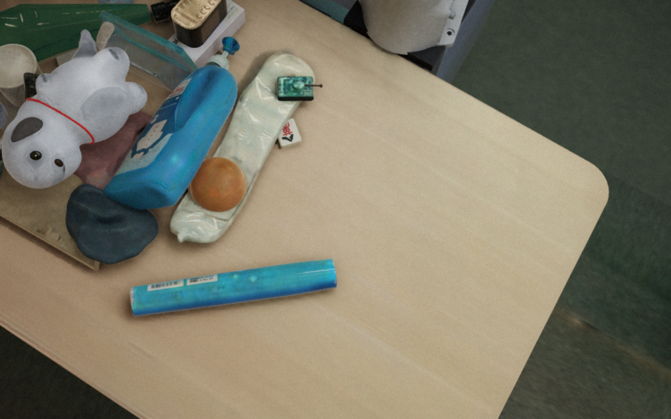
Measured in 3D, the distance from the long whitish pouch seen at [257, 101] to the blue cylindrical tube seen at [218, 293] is 31.9 cm.
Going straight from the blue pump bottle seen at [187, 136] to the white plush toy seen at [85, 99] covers 14.6 cm.
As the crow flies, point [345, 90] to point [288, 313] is 38.2 cm.
